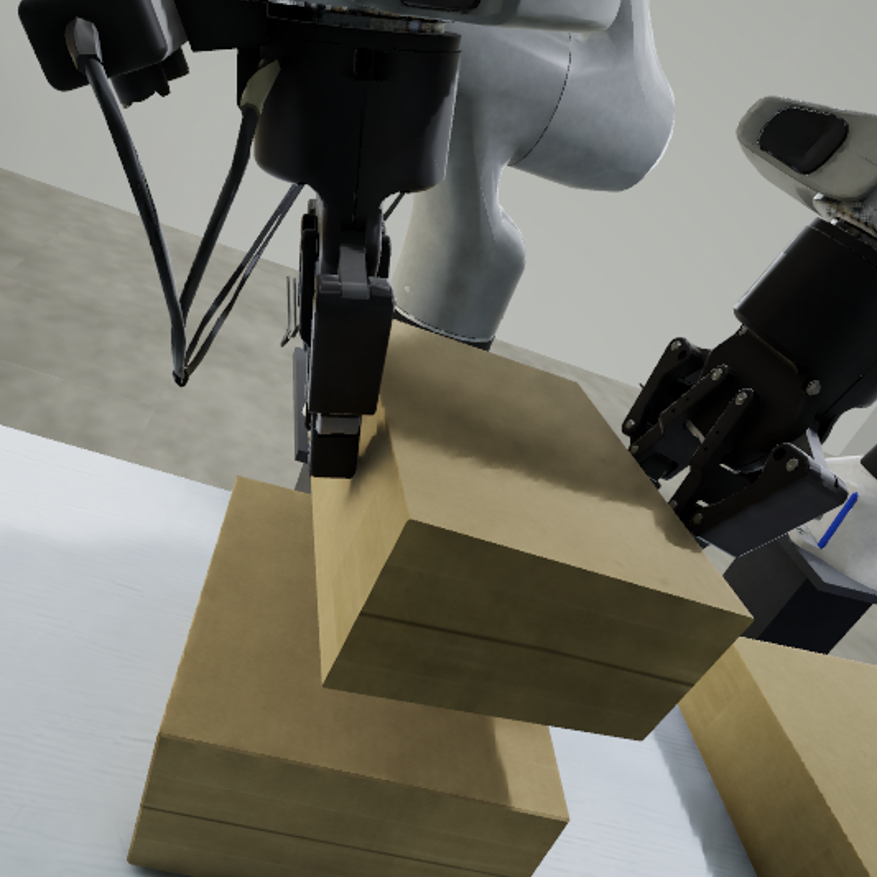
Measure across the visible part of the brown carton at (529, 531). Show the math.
Real size ≈ 18.6 cm
Edges: (312, 495), (712, 563)
Size in pixels = √((712 - 312)² + (563 - 495)²) = 406 px
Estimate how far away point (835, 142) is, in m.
0.322
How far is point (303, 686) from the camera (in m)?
0.387
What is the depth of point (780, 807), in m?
0.517
